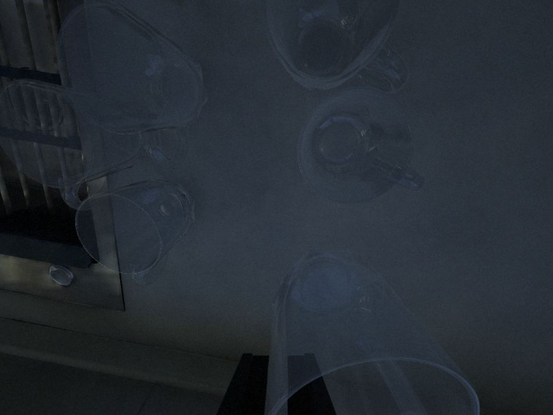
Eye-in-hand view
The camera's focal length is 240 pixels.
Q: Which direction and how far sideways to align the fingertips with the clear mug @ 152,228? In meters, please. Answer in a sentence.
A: The lateral shift required before the jaws line up with the clear mug @ 152,228 is 0.144 m left.
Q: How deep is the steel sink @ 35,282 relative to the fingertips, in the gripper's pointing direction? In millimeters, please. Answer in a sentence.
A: The fingertips would draw level with the steel sink @ 35,282 after a forward move of 236 mm.
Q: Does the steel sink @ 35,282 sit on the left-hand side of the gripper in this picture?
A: Yes
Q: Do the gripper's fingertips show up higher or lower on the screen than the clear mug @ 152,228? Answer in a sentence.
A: The gripper's fingertips are lower in the picture.
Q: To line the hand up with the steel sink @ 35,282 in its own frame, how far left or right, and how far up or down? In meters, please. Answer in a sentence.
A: To line the gripper up with the steel sink @ 35,282 in its own frame, it should move 0.350 m left and 0.024 m down.
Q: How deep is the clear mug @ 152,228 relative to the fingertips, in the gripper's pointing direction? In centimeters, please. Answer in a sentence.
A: Looking down the gripper's axis, the fingertips are behind the clear mug @ 152,228 by 16.5 cm.
